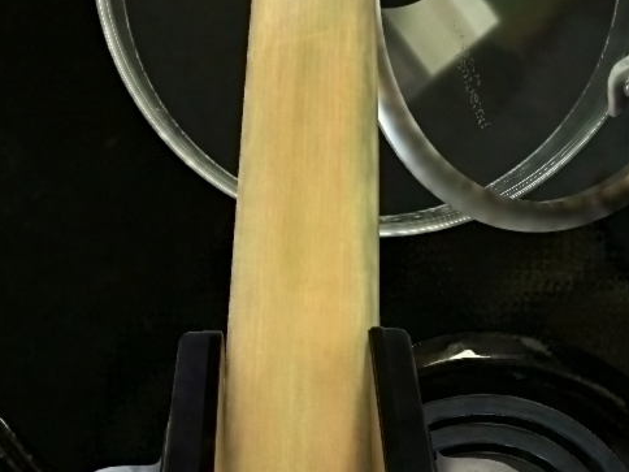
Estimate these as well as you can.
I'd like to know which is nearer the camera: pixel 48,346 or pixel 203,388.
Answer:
Pixel 203,388
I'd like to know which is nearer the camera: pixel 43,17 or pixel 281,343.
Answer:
Pixel 281,343
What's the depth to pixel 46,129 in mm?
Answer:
421 mm
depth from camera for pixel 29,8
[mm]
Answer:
418 mm
